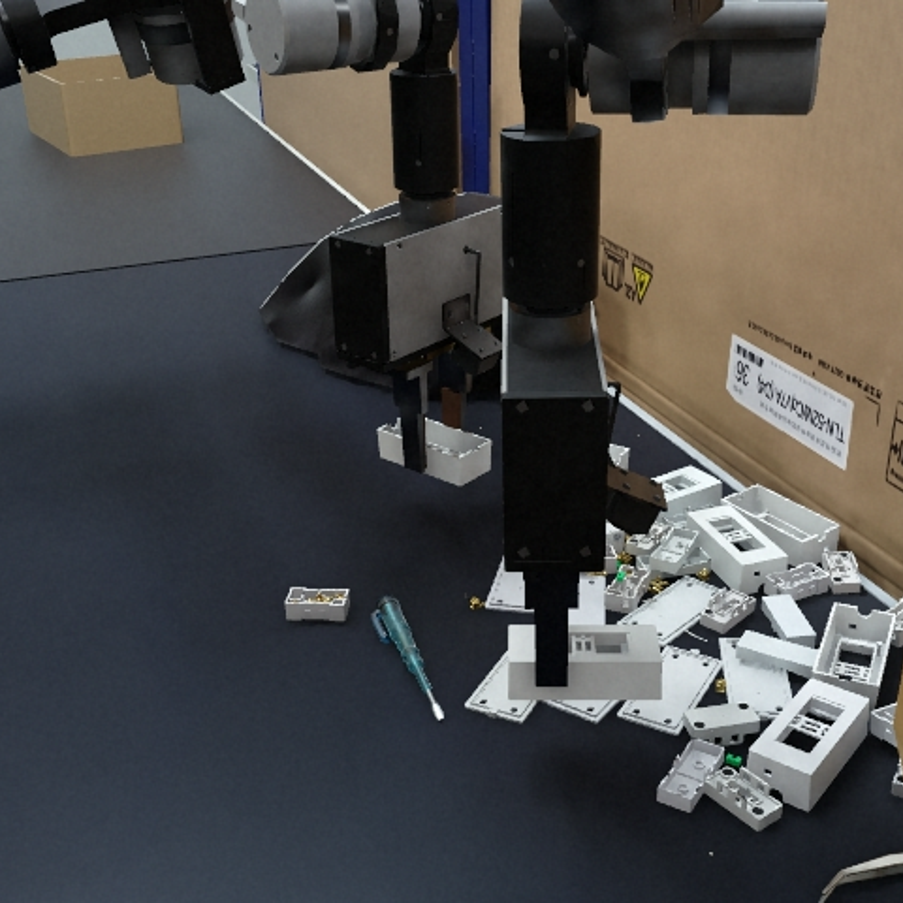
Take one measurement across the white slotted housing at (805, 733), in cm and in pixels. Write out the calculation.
True size ≈ 4.2 cm
Edges: (778, 713), (844, 764)
Size in the image = √((844 - 778)² + (764 - 713)²) = 83 px
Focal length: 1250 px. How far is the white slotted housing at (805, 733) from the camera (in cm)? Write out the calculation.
Distance = focal length · true size / size in the image = 1250 · 4.2 / 83 = 63.3 cm
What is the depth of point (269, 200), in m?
1.810
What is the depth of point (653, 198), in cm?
102.3
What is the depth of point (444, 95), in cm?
77.3
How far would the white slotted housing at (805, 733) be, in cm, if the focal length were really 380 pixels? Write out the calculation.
Distance = focal length · true size / size in the image = 380 · 4.2 / 83 = 19.2 cm
